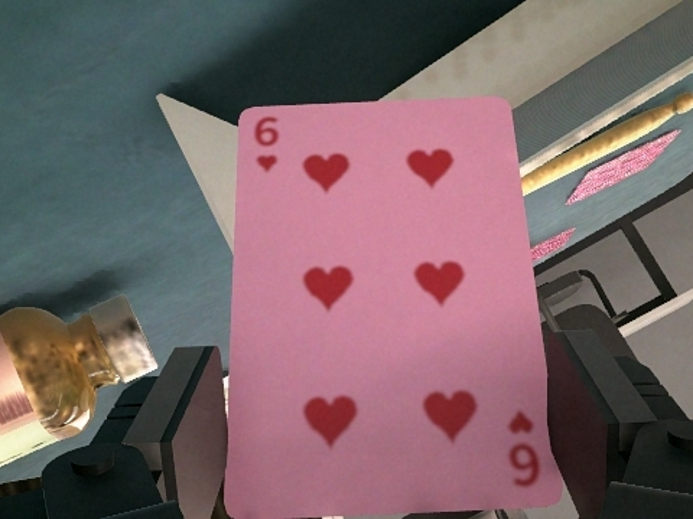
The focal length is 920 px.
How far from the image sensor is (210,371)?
0.146 m

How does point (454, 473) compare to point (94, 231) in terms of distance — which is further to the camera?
point (94, 231)

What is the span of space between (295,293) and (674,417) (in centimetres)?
7.4

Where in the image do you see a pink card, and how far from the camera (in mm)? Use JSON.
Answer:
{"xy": [383, 405], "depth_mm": 161}

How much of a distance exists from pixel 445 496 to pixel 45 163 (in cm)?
23.3

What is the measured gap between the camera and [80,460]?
0.361ft

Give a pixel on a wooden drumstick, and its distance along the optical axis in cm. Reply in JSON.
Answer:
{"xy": [634, 131], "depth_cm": 66.5}

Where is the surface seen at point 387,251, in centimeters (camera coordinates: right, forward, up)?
(0.8, 17.5, 0.2)

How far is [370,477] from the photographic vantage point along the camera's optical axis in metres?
0.155

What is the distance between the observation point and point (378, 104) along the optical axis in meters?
0.192

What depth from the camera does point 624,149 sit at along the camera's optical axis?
0.766 m

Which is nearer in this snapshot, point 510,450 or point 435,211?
point 510,450

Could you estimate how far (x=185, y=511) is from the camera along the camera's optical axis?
4.92 inches

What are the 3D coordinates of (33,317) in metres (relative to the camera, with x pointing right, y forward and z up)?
(-0.147, 0.436, -0.028)

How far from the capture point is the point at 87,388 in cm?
44.1

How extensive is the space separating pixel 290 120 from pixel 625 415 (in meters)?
0.100

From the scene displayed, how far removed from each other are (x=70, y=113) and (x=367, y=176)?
164mm

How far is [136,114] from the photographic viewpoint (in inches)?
13.13
